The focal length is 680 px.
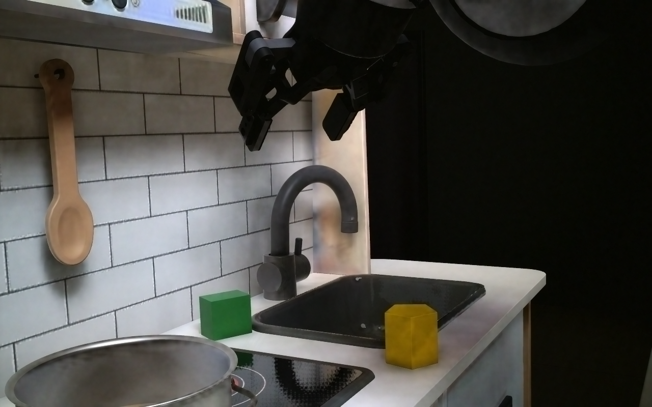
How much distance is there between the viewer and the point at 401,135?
7.155ft

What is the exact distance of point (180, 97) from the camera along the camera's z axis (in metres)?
0.649

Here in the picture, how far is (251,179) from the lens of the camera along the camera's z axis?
2.474 feet

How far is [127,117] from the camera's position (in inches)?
23.32

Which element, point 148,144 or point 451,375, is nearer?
point 451,375

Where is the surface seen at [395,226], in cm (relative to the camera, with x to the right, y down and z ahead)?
(22.1, 7.4, 218.8)

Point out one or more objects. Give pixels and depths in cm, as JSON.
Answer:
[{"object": "wooden spoon", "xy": [66, 236], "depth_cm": 50.3}, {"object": "tap spout", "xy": [341, 189], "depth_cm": 79.8}, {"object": "yellow block", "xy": [407, 336], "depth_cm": 51.6}, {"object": "green block", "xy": [222, 316], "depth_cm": 60.9}]

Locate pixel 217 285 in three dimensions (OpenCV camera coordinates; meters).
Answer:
(-0.112, 0.085, 0.707)

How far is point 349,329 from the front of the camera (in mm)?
806

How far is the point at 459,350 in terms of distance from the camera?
0.559 meters

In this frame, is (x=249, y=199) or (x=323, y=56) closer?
(x=323, y=56)

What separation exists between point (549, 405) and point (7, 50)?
165.9 centimetres

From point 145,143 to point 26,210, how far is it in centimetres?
13.5

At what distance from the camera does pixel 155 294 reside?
627 mm

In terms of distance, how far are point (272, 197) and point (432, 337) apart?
322mm

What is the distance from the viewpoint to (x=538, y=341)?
231.5cm

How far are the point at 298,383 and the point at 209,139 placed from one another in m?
0.295
